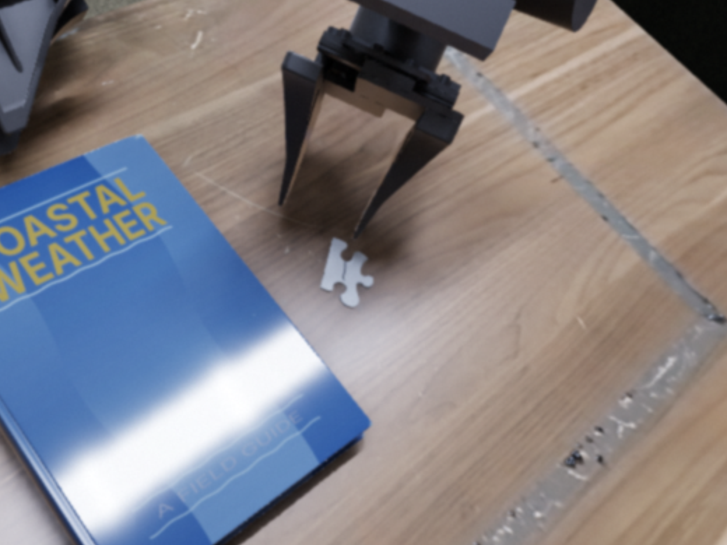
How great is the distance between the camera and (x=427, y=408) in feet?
1.596

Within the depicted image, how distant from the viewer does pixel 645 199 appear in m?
0.641

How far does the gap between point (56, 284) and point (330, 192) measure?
7.94 inches

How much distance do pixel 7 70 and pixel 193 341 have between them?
0.184 meters

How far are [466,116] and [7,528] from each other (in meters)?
0.440

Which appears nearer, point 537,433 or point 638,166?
point 537,433

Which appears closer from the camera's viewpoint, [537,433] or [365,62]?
[365,62]

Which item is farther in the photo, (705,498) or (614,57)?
(614,57)

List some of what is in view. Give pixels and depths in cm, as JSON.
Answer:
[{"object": "blue book", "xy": [140, 327], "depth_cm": 43.4}]

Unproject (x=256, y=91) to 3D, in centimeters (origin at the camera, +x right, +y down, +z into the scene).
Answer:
(-8.0, -13.6, 58.1)

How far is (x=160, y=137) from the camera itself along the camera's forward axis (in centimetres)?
53.4

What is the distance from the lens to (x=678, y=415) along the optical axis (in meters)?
0.539

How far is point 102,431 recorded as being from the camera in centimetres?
39.8

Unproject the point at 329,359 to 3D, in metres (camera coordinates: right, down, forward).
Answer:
(-0.021, 0.054, 0.484)

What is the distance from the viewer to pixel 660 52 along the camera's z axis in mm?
752

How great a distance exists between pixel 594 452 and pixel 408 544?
14.4 cm

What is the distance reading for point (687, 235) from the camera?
2.075ft

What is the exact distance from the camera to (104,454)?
393mm
